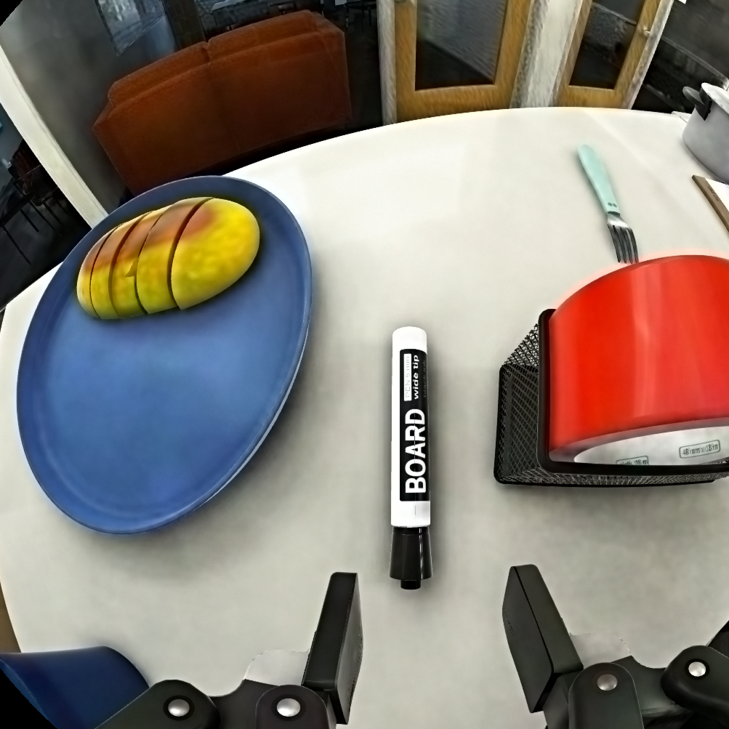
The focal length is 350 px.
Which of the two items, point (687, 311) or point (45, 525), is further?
point (45, 525)

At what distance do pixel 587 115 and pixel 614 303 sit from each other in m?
0.361

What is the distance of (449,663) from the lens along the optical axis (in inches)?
4.75

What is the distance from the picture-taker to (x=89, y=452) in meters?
0.172

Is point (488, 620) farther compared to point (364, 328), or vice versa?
point (364, 328)

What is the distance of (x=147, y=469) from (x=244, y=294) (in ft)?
0.378

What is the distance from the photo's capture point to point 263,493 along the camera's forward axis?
161 millimetres

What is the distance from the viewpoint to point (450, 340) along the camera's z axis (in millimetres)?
181

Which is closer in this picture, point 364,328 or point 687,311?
point 687,311

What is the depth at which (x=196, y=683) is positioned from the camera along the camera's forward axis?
0.401 ft

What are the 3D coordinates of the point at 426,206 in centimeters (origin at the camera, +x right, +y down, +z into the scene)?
(4.0, -10.6, 21.8)

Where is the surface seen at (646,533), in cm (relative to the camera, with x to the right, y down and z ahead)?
(14.4, 9.2, 12.8)

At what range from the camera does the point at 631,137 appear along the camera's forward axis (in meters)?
0.249

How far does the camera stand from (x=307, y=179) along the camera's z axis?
240 millimetres

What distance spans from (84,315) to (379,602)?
272 millimetres

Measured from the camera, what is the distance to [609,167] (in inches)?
8.97

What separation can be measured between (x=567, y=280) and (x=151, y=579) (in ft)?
0.980
